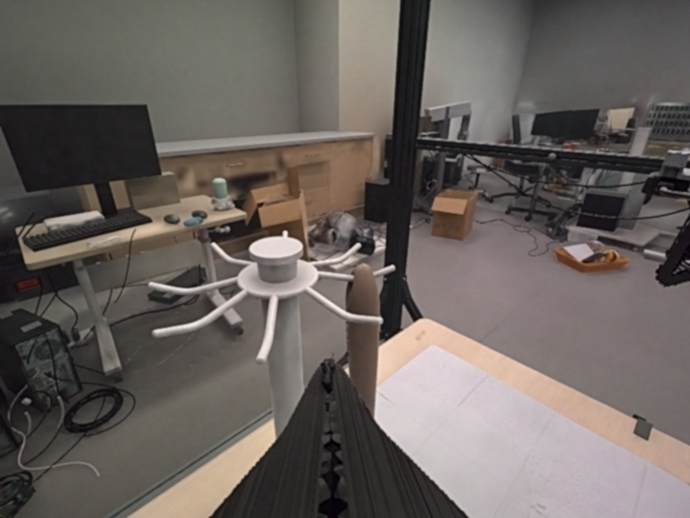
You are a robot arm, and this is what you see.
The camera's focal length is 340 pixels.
Q1. Depth to the point at [121, 271], please. Tell me briefly.
A1. 1.70 m or so.

Q2. 0.4 m — is the white utensil stand at [281, 352] closer than that to the camera? Answer yes or no.
A2. Yes

Q3. Work out whether the point at [623, 406] or the point at [15, 486] is the more distant one. Answer in a sentence.
A3. The point at [623, 406] is farther.

Q4. Please report the distance between the lens and the point at [155, 513]. Tell me briefly.
A4. Depth: 0.47 m.

Q5. Find the depth of the point at [134, 197]. Tell me briefly.
A5. 1.73 m or so.

Q6. Give the depth of the point at [407, 196] relative to the camera. Answer in a sentence.
A6. It's 1.47 m away.

Q7. I'm checking: the point at [22, 324] further than 2 m from the camera? Answer yes or no.
A7. No

Q8. How far off is the point at [623, 406] from the white utensil stand at [281, 352]? Answer in a sentence.
A8. That's roughly 1.80 m.

